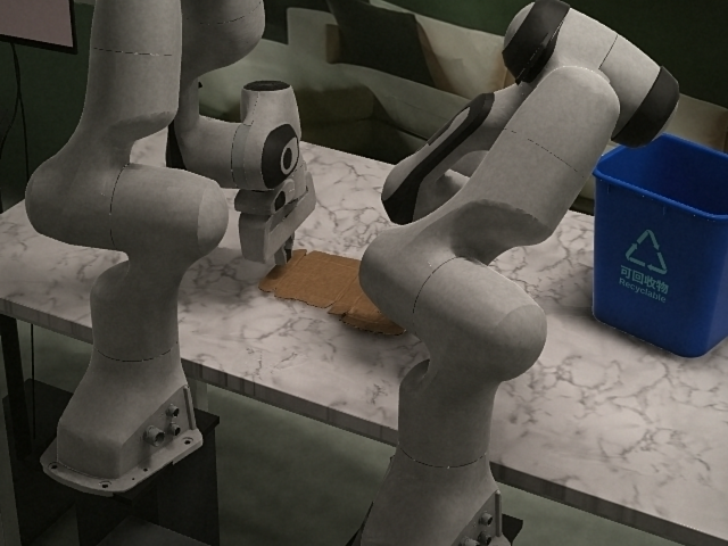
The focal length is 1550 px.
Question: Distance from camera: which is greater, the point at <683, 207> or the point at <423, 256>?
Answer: the point at <683, 207>

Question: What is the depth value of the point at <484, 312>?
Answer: 1.65m

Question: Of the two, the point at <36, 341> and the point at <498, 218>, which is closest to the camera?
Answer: the point at <498, 218>

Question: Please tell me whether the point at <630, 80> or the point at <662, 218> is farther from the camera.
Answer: the point at <662, 218>

